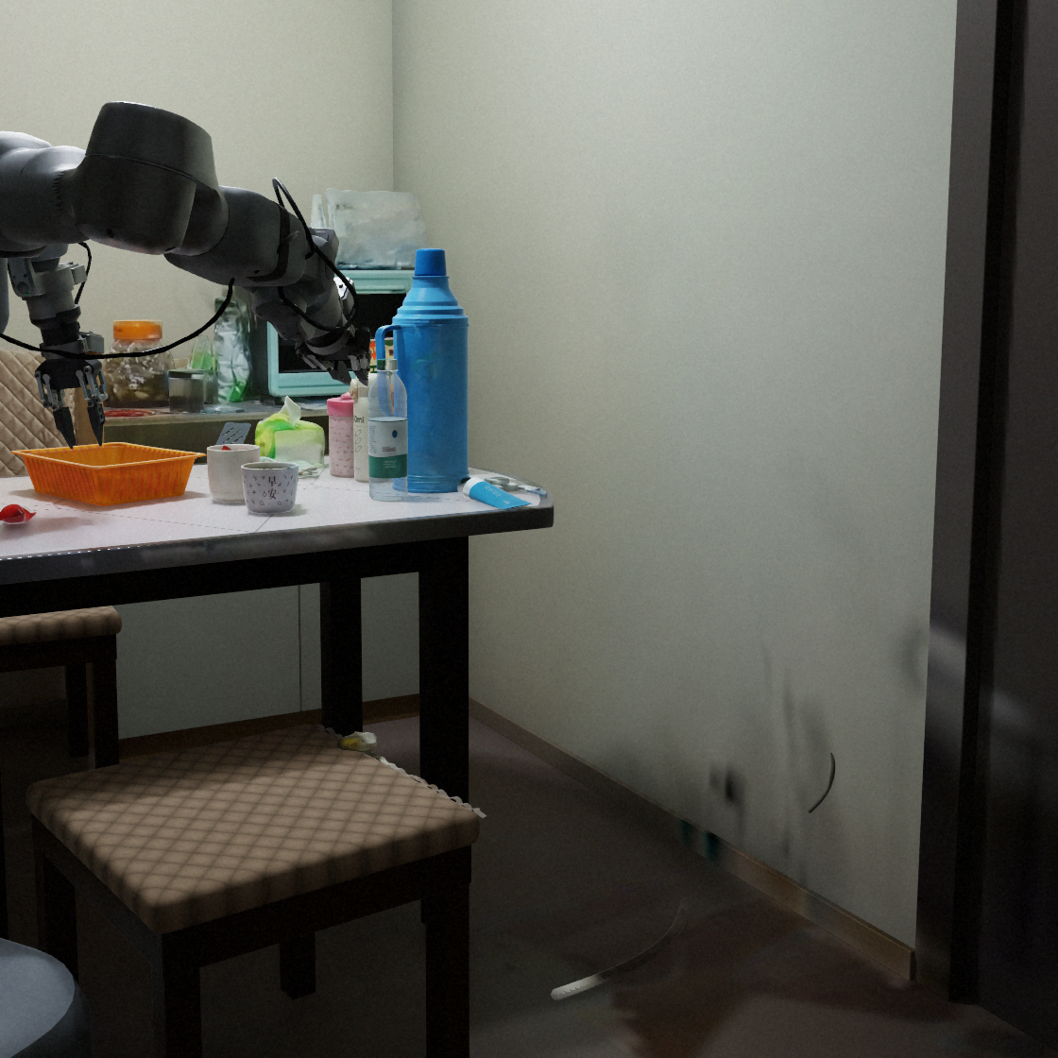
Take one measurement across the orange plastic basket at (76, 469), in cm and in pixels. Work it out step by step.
True span ≈ 26.3 cm
Opposite edges: (31, 480), (192, 467)
Span in the image = √((192 - 31)² + (480 - 467)²) = 162 px
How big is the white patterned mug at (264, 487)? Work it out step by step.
True span ≈ 7.8 cm
Opposite edges: (243, 487), (297, 487)
Span in the image = 297 - 243 = 54 px
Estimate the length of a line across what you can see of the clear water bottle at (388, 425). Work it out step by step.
True span ≈ 19.8 cm
Opposite edges: (388, 370), (388, 501)
Span in the image = 501 - 370 = 131 px
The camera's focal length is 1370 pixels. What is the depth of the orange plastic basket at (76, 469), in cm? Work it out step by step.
Depth = focal length · true span / span in the image = 1370 · 26.3 / 162 = 222.4 cm
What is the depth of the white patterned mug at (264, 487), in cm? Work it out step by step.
Depth = focal length · true span / span in the image = 1370 · 7.8 / 54 = 197.9 cm
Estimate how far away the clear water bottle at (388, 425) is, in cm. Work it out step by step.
Depth = focal length · true span / span in the image = 1370 · 19.8 / 131 = 207.1 cm
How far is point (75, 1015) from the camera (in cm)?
149.8
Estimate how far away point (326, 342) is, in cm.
160.7
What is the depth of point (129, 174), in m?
1.083
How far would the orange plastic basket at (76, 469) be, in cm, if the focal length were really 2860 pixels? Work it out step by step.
Depth = focal length · true span / span in the image = 2860 · 26.3 / 162 = 464.3 cm
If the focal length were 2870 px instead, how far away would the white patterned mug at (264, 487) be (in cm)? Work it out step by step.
Depth = focal length · true span / span in the image = 2870 · 7.8 / 54 = 414.6 cm
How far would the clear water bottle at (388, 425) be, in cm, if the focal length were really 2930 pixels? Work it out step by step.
Depth = focal length · true span / span in the image = 2930 · 19.8 / 131 = 442.9 cm
